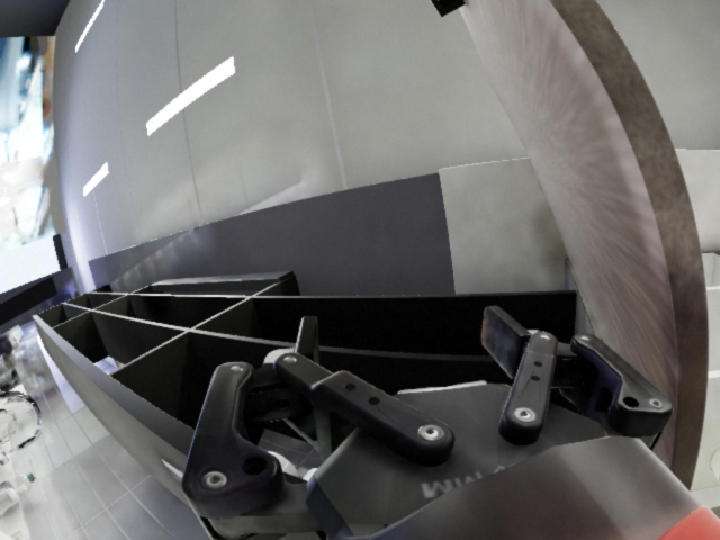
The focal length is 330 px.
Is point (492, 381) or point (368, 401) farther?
point (492, 381)

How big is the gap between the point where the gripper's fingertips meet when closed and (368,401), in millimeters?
93

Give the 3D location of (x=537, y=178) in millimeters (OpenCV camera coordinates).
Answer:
(555, -287, 899)

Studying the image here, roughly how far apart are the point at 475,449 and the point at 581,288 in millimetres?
817

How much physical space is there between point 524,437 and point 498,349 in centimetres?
8.3

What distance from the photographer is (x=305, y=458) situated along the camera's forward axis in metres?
0.791

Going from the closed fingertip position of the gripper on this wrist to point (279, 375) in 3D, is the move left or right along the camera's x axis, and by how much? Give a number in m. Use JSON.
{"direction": "left", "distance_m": 0.048}

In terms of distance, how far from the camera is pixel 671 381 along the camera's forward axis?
0.342 ft

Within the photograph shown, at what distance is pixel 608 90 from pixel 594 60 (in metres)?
0.012

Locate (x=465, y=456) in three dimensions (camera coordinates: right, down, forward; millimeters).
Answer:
(25, 45, 67)

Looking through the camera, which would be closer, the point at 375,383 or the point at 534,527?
the point at 534,527

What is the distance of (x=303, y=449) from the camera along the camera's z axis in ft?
2.720

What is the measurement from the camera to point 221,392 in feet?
0.292

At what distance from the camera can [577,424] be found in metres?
0.071

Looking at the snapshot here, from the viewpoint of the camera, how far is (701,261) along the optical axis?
0.080 m

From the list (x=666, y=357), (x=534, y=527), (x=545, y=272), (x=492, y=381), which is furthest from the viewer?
(x=545, y=272)

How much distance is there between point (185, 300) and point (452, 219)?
1.298 metres

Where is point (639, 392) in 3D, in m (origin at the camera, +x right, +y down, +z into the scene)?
(0.090, 0.039, 0.073)

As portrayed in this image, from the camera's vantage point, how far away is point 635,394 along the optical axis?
0.073m

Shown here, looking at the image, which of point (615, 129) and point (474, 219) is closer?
point (615, 129)

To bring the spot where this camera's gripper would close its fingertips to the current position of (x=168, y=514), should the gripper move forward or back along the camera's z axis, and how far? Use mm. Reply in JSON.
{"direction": "forward", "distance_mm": 411}

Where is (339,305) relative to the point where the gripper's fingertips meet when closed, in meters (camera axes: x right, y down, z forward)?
(-0.086, 0.085, 0.859)

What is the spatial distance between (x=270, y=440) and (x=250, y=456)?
3.206ft

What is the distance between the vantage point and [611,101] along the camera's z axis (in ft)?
0.273

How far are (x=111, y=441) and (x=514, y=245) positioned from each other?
1.632 meters

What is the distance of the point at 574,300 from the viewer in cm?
69.6

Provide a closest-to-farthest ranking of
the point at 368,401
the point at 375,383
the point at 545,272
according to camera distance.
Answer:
the point at 368,401
the point at 375,383
the point at 545,272
